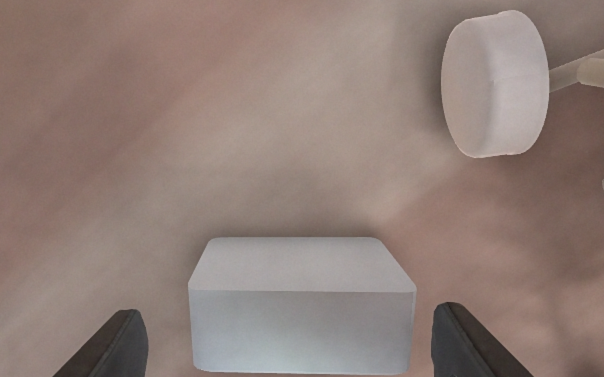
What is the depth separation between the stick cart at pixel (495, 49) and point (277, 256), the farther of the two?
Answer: Point (277, 256) is 26 mm farther back.
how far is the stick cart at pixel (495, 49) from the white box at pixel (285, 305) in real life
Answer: Straight line: 68 mm.
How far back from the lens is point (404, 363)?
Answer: Close to 100 mm.
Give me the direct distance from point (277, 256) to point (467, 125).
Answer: approx 56 mm
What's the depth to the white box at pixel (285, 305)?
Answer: Estimated at 95 mm.
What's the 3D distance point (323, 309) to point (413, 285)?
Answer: I get 21 mm.
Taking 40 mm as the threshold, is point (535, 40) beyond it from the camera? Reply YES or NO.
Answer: YES
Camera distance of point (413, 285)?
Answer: I'd estimate 98 mm.
